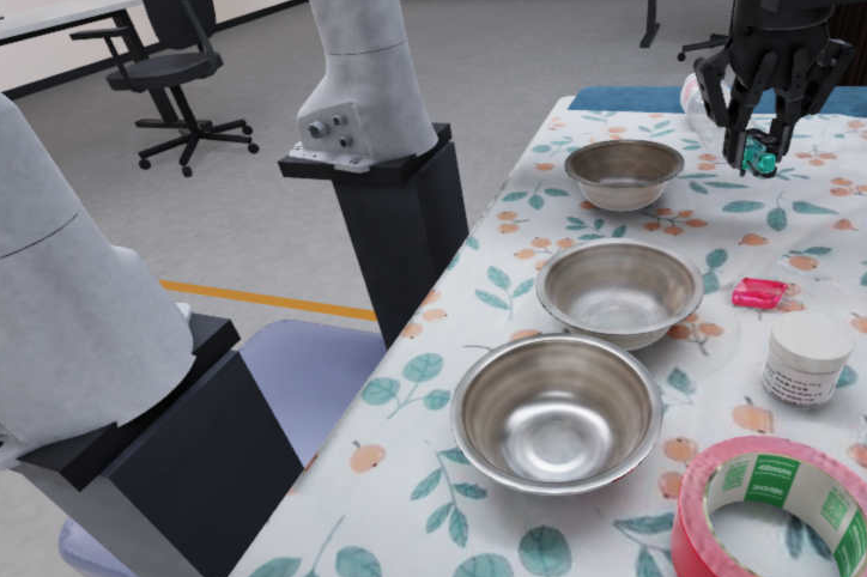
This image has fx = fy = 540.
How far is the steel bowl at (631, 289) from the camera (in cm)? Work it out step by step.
Real size ≈ 13.2 cm
Opposite edges: (543, 265), (693, 313)
Size in pixels = √((693 − 543)² + (313 − 265)²) = 157 px
Distance = focal length × real size ÷ size in pixels = 540 × 13.2 ÷ 157 = 45.4 cm
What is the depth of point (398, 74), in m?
0.712
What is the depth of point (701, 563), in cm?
26.0
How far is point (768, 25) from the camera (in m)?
0.425
